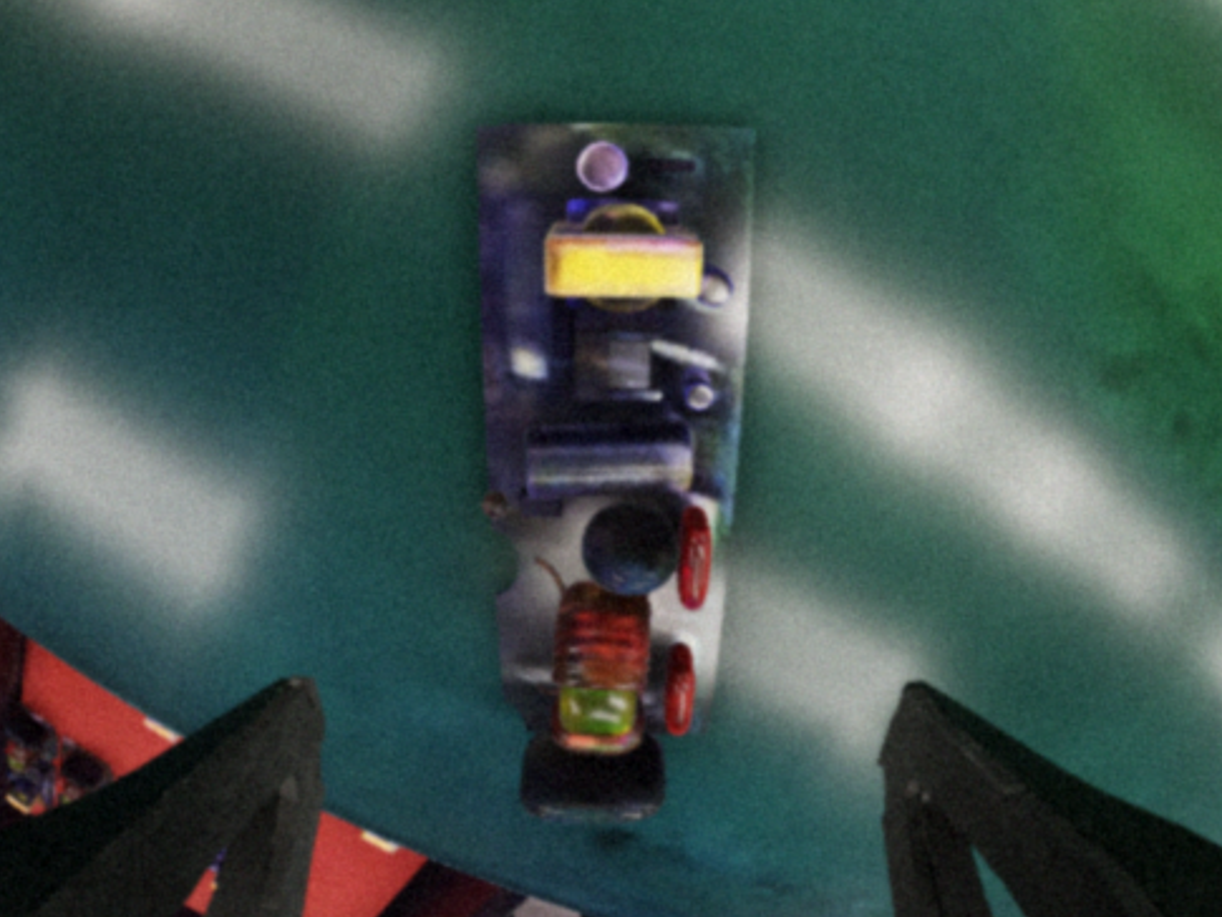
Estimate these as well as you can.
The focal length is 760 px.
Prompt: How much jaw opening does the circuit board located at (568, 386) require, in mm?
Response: 61 millimetres

